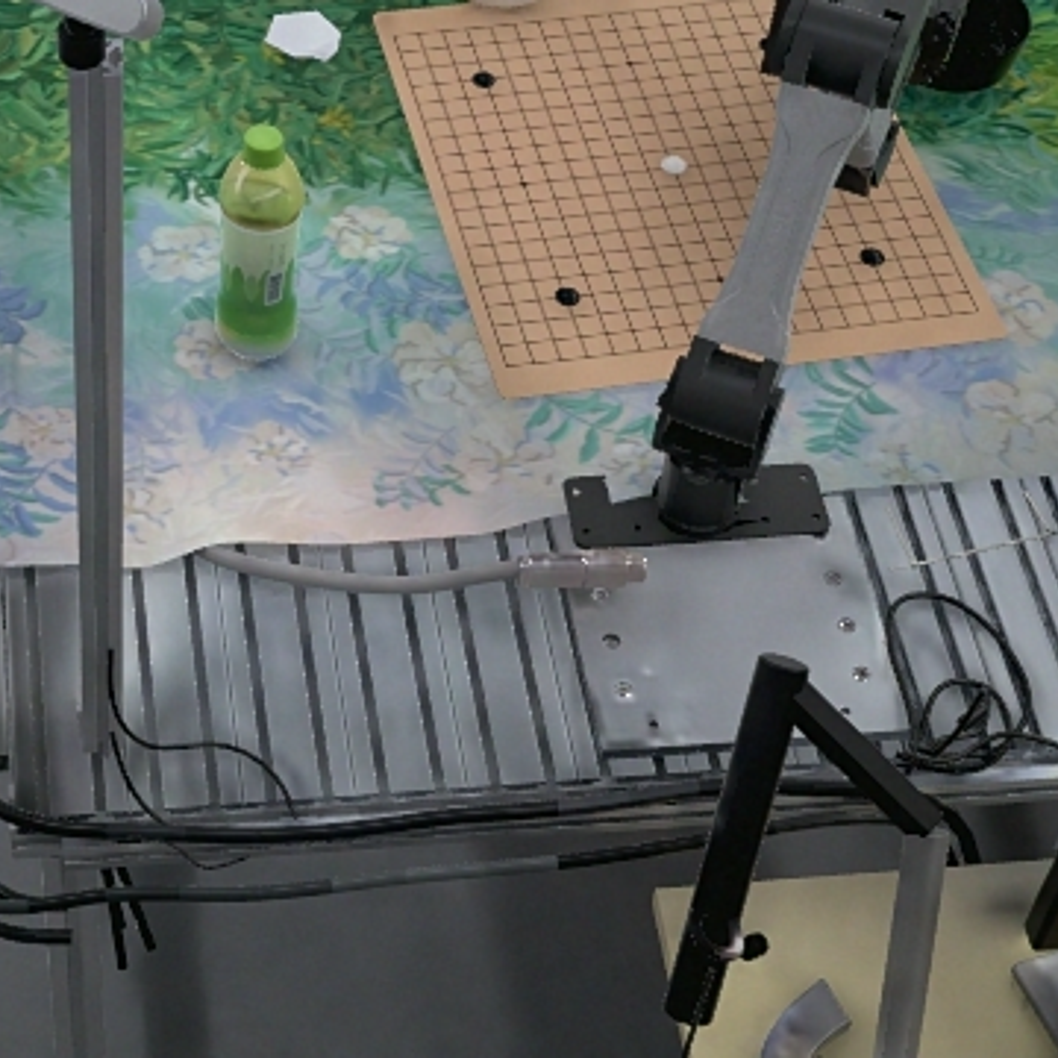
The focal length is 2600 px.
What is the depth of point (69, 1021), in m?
2.040
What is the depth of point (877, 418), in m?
2.082
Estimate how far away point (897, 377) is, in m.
2.113
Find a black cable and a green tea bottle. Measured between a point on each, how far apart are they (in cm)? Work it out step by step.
Black cable: pixel (536, 868), depth ≈ 181.7 cm
Green tea bottle: pixel (271, 315), depth ≈ 205.9 cm
Gap across the image ≈ 44.8 cm
Depth gap = 205.9 − 181.7 = 24.2 cm
Straight-line distance = √(gap across the image² + depth gap²) = √(44.8² + 24.2²) = 50.9 cm
